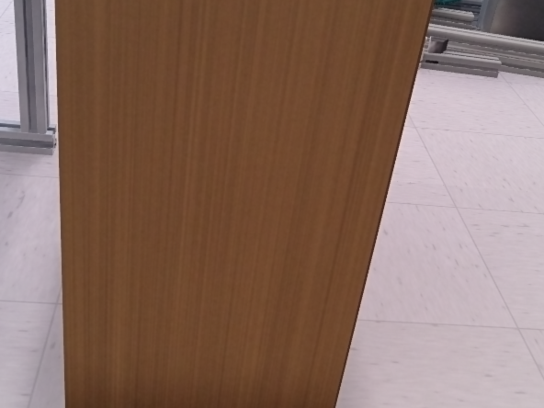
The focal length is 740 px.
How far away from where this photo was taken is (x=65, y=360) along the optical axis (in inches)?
27.69

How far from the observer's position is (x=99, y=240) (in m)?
0.633

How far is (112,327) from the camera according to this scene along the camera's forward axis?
2.249ft

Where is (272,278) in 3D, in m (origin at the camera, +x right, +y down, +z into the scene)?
(0.000, 0.067, 0.668)

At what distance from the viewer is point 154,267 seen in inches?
25.68

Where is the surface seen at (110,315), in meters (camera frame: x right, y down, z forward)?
(-0.147, 0.101, 0.678)

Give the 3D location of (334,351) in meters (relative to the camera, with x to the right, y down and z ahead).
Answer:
(0.061, 0.143, 0.720)

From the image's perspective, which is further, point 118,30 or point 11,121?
point 11,121

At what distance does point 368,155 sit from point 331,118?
47 millimetres

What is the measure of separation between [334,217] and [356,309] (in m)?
0.106

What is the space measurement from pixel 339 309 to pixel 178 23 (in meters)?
0.305

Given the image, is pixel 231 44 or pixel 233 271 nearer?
pixel 231 44

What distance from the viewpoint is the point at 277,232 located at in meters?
0.641

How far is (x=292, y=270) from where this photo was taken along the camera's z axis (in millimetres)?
664

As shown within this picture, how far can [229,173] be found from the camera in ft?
1.990

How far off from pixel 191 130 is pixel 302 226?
131 mm

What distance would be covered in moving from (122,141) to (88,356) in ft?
0.762

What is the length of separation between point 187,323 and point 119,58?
262 millimetres

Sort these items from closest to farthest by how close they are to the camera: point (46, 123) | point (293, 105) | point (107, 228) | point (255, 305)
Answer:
point (293, 105), point (107, 228), point (255, 305), point (46, 123)

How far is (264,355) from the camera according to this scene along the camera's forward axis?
71.7 cm

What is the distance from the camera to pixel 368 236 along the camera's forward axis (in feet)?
2.132

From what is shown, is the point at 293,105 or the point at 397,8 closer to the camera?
the point at 397,8

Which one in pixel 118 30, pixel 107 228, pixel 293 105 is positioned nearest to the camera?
pixel 118 30
